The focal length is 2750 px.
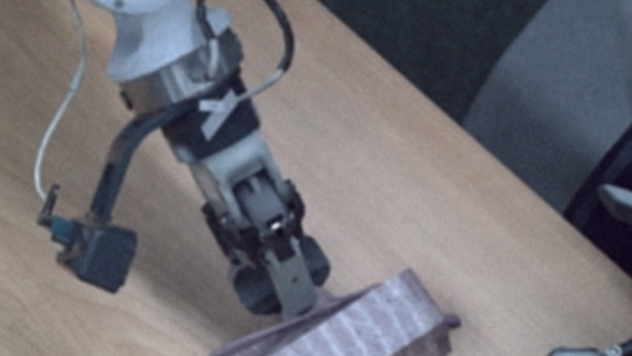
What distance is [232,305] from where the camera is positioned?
1.734 meters

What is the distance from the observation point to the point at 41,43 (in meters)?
1.846

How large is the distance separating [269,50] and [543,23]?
0.408 meters

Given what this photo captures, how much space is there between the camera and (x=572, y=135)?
2101mm

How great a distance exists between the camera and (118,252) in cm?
159.9

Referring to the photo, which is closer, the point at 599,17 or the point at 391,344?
the point at 391,344

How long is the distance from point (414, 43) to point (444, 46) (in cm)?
2.9

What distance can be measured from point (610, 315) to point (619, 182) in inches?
15.45

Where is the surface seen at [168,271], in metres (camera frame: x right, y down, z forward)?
(-0.093, 0.060, 1.750)

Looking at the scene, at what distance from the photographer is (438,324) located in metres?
1.662

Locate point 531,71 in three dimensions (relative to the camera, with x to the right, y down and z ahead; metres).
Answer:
(0.168, -0.083, 2.147)

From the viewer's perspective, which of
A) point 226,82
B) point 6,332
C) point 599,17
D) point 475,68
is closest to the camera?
point 226,82

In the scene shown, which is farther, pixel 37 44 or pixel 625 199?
pixel 37 44

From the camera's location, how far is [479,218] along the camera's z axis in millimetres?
1753

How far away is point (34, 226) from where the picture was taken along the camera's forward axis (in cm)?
177.4

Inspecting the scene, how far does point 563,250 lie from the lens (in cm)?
173.7

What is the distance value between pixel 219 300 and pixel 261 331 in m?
0.069

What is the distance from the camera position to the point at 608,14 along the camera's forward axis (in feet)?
7.072

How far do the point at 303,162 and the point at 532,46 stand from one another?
1.413ft

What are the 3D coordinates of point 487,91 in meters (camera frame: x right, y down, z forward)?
(0.134, -0.068, 2.156)

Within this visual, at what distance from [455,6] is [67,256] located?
1.043 metres

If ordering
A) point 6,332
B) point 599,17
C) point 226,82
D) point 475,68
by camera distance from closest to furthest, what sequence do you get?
point 226,82 → point 6,332 → point 599,17 → point 475,68

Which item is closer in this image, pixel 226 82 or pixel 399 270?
pixel 226 82
